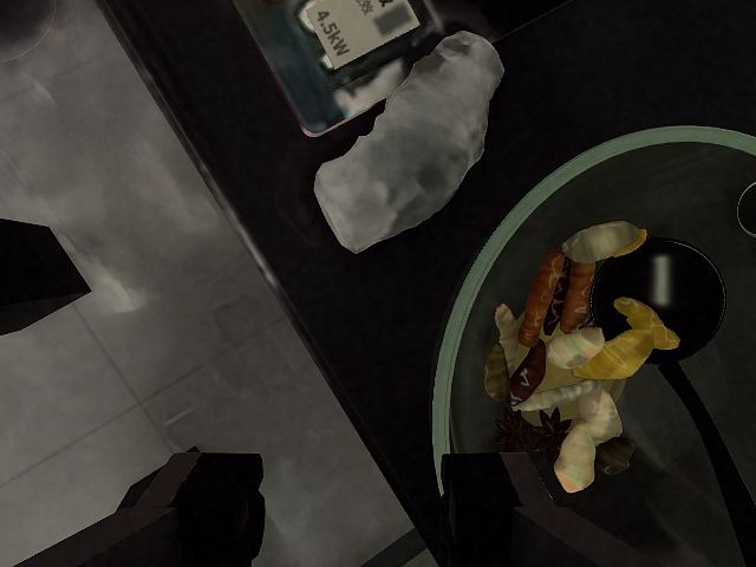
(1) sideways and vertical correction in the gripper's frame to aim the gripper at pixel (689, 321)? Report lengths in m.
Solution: 0.159m to the right and 0.017m down
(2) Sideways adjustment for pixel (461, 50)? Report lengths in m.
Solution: 0.042m to the right
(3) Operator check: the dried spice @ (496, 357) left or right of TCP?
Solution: right
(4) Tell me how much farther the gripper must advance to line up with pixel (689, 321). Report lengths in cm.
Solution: 15.8cm
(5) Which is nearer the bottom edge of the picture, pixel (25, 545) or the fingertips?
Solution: pixel (25, 545)
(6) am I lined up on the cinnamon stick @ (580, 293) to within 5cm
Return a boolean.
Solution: false
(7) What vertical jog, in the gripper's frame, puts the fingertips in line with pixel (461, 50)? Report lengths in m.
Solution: 0.109m up
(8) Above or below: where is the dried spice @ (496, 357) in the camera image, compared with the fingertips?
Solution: above
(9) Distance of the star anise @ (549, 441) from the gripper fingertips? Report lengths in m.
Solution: 0.192m
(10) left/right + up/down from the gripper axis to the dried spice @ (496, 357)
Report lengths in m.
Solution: 0.062m to the right and 0.031m down
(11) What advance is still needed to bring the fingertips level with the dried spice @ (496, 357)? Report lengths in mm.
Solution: 148mm
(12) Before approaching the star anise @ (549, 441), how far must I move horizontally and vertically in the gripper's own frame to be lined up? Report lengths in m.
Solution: 0.091m to the right and 0.077m down
